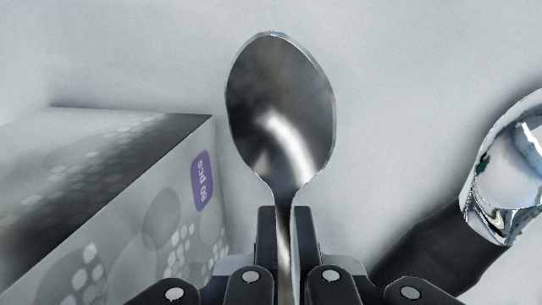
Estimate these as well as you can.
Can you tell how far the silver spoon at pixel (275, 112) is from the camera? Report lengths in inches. The camera is separated from the silver spoon at pixel (275, 112) by 5.0 in.
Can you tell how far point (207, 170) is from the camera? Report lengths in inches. The camera is separated from point (207, 170) by 7.7 in.
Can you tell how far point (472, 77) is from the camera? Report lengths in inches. The camera is separated from point (472, 77) by 6.2 in.
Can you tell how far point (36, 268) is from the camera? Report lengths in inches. The camera is separated from point (36, 268) by 4.0 in.
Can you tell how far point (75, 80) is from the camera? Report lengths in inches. The camera is separated from point (75, 80) by 8.4 in.
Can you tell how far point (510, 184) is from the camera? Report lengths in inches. The camera is separated from point (510, 184) by 6.1 in.
